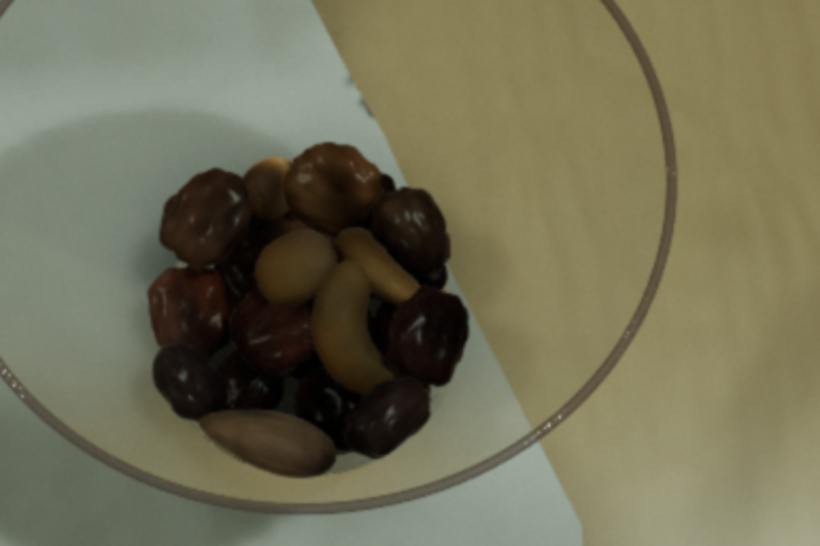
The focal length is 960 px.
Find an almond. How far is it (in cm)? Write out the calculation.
Pixel: (289, 455)
Endpoints: (201, 417), (335, 462)
Size in the image = √((335 - 201)² + (462 - 417)²) = 141 px
Physical size ≈ 2.3 cm
Depth = focal length · physical size / size in the image = 960 · 2.3 / 141 = 15.7 cm
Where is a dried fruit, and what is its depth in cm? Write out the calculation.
Pixel: (432, 349)
Endpoints: (413, 378), (442, 291)
Size in the image = √((442 - 413)² + (378 - 291)²) = 92 px
Physical size ≈ 1.5 cm
Depth = focal length · physical size / size in the image = 960 · 1.5 / 92 = 15.7 cm
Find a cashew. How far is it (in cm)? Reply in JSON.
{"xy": [351, 370], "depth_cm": 15.9}
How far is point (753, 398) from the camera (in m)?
0.175
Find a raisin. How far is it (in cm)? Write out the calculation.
Pixel: (428, 236)
Endpoints: (391, 192), (431, 273)
Size in the image = √((431 - 391)² + (273 - 192)²) = 90 px
Physical size ≈ 1.6 cm
Depth = focal length · physical size / size in the image = 960 · 1.6 / 90 = 17.1 cm
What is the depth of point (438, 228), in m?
0.166
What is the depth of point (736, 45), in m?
0.202
